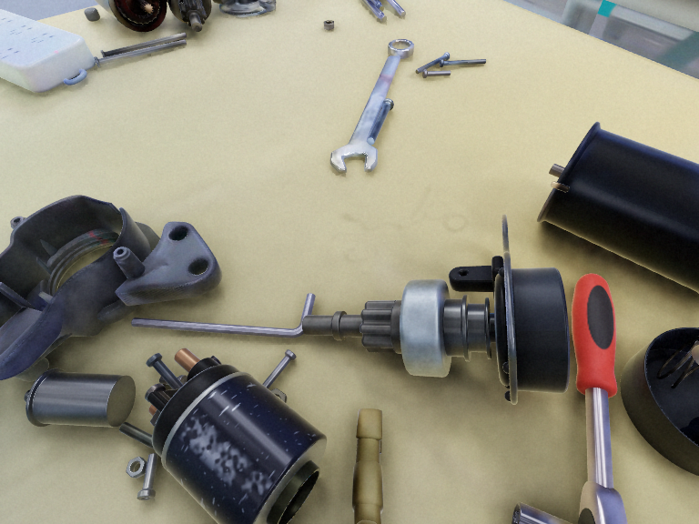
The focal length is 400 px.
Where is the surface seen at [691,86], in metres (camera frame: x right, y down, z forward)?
(0.314, -0.161, 0.364)

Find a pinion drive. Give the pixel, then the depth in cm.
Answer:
(466,328), 17.9 cm

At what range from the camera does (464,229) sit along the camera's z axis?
270 millimetres

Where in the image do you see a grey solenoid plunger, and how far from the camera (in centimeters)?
(62, 398), 18.4 centimeters

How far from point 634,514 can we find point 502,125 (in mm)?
281

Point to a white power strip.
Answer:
[51,53]

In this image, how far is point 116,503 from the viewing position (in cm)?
17.9

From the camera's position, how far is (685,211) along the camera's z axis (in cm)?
20.0

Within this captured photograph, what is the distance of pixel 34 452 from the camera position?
194 millimetres

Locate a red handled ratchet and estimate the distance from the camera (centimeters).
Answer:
[598,352], 19.4 centimeters

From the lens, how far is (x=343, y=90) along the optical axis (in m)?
0.382

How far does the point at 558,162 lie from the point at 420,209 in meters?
0.122

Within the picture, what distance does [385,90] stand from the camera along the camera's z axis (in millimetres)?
368

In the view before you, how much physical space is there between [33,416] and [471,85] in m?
0.406

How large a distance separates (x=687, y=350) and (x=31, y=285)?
369 mm

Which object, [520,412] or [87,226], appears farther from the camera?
[87,226]

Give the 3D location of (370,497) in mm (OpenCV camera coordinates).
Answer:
(8, 91, 153)

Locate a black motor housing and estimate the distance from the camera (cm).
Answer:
(597, 204), 21.9 cm

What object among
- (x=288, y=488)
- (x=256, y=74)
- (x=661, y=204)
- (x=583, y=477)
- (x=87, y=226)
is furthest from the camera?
(x=256, y=74)

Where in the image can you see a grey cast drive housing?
(35,262)

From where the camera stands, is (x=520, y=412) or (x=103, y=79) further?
(x=103, y=79)

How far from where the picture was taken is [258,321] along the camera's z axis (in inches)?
9.17

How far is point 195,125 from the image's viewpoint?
355 millimetres
